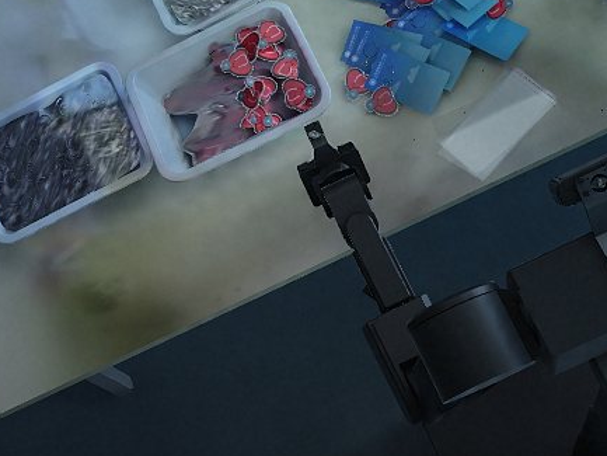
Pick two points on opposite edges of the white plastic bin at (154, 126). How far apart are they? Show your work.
Real span: about 32.9 cm
Opposite edges: (143, 132), (311, 48)
Span in pixels = sqrt((311 - 143)^2 + (132 - 48)^2) = 188 px
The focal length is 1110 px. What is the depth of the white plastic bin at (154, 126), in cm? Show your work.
Distance from the camera = focal length * real span / span in pixels = 1110 * 32.9 / 188 = 194.2 cm
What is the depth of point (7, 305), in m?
2.021
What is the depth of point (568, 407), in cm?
219.6
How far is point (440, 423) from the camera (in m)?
2.246
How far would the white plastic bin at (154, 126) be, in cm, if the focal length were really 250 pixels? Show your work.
Distance from the camera = focal length * real span / span in pixels = 250 * 32.9 / 188 = 43.8 cm
